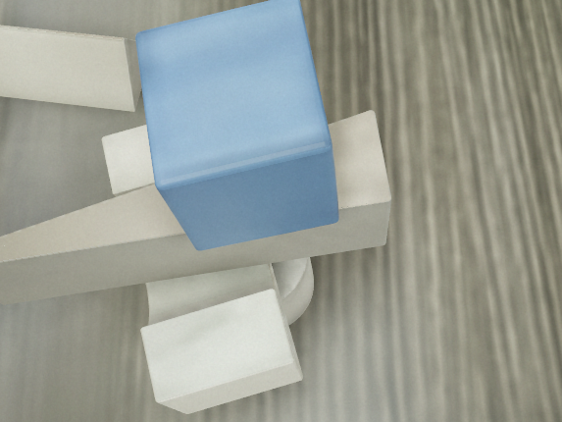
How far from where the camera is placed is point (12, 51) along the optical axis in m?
0.231

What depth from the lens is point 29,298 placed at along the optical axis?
16.9cm

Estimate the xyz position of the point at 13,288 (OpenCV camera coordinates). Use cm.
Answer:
(-5.7, 1.7, 16.0)

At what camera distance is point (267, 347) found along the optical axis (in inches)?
5.91

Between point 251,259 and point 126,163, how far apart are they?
3.6cm

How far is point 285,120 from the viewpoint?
11.5cm

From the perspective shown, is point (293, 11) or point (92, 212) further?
point (92, 212)

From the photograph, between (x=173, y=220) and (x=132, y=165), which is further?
(x=132, y=165)

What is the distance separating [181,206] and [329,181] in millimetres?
24

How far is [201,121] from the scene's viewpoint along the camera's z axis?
11.6 centimetres

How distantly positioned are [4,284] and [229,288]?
0.048 m

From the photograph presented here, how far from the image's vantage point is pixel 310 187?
0.406 ft

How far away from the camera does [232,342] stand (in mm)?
151

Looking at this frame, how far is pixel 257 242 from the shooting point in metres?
0.154

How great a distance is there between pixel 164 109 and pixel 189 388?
0.197 feet

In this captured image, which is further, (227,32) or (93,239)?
(93,239)

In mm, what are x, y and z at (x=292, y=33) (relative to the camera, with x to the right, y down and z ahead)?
(2, -29, 120)
